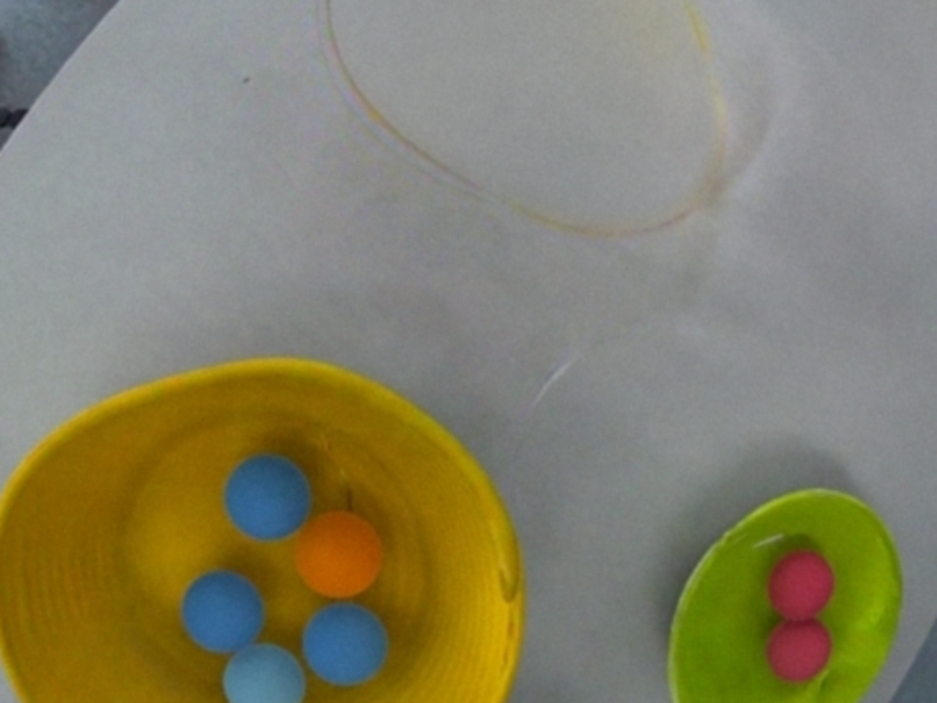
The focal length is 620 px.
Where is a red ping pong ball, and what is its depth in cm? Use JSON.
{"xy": [812, 592], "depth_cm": 26.1}
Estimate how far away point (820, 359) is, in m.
0.32
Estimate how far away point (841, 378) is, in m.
0.32
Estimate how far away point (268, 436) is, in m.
0.29
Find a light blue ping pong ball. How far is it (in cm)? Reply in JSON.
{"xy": [268, 675], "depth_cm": 24.7}
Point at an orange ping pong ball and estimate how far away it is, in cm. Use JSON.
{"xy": [328, 549], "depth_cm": 25.0}
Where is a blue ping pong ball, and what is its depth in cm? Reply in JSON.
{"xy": [334, 638], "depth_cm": 24.8}
